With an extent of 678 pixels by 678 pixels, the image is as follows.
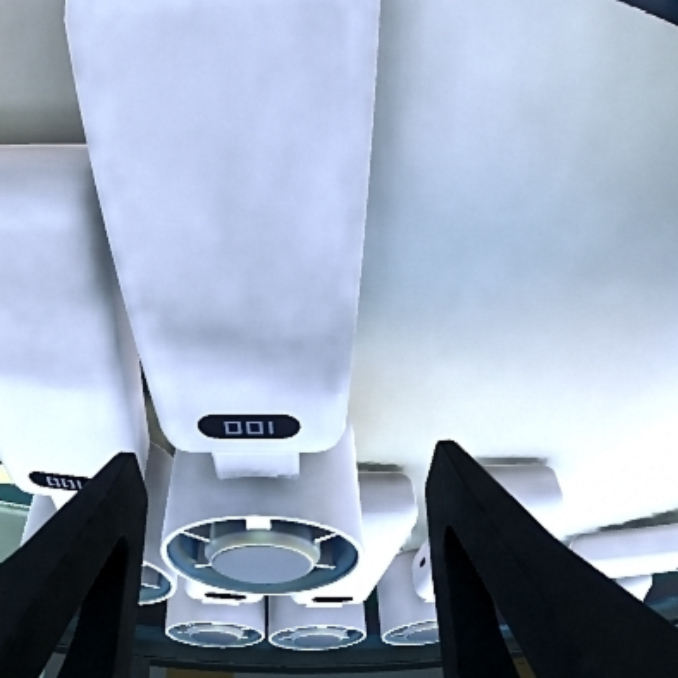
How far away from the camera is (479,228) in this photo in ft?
0.383

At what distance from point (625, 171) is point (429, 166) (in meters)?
0.046

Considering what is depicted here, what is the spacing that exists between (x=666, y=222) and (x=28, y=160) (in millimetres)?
140

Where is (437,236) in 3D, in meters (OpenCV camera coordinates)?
(0.022, -0.023, 0.118)

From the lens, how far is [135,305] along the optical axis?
84 millimetres

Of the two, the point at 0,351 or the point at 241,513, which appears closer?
the point at 0,351

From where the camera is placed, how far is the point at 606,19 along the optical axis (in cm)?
7.8

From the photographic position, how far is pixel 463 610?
7.9 centimetres

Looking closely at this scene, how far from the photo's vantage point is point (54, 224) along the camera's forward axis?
0.077m

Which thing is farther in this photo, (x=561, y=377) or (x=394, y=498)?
(x=394, y=498)

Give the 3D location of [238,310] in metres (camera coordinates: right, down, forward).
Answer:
(-0.016, -0.005, 0.086)

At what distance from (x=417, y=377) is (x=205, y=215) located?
102 millimetres

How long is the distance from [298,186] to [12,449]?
0.101 meters

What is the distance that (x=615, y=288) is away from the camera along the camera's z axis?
0.439 ft

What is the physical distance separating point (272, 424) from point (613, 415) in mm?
147

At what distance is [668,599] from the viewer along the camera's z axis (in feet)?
2.542

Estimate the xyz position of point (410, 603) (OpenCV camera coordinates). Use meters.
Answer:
(0.042, 0.146, 0.274)

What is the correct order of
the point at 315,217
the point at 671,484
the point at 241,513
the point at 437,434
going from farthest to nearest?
the point at 671,484 > the point at 437,434 > the point at 241,513 > the point at 315,217

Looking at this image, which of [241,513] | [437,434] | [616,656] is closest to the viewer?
[616,656]

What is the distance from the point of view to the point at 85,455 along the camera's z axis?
119 millimetres

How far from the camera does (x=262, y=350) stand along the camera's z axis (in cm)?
9.2

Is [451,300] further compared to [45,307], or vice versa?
[451,300]
